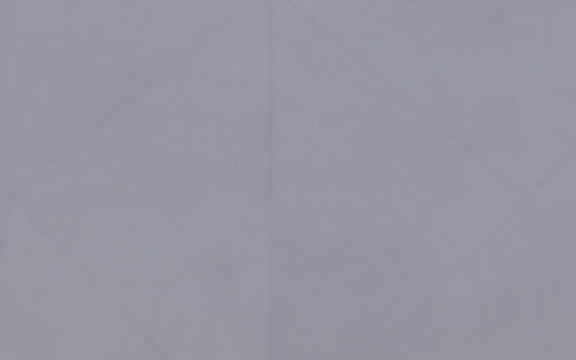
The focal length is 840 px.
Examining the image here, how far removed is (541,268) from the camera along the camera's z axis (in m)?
0.164

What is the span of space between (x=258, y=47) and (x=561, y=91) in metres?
0.066

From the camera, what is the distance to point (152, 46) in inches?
7.13

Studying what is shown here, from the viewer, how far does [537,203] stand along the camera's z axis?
0.170m

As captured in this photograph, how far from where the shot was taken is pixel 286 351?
0.157 metres

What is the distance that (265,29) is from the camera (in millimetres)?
185

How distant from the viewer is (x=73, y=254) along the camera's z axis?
0.162 m

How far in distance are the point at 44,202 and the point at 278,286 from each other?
1.93 inches

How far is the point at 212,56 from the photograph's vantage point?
0.181 metres

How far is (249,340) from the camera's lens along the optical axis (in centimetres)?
15.7

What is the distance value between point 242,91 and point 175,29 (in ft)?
0.070

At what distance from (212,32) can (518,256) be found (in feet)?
0.263

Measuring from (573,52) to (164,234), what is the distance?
0.318 ft

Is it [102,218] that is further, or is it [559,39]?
[559,39]

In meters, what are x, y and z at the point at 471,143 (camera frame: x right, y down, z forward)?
(0.038, -0.008, 0.175)

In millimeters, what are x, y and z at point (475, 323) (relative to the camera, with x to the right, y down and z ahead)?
(35, 27, 160)

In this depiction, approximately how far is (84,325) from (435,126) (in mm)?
81

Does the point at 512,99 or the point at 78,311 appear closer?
the point at 78,311

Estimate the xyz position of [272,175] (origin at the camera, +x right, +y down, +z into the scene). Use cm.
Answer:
(-0.3, -0.1, 17.1)

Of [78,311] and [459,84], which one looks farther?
[459,84]

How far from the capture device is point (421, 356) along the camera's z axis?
0.157 metres
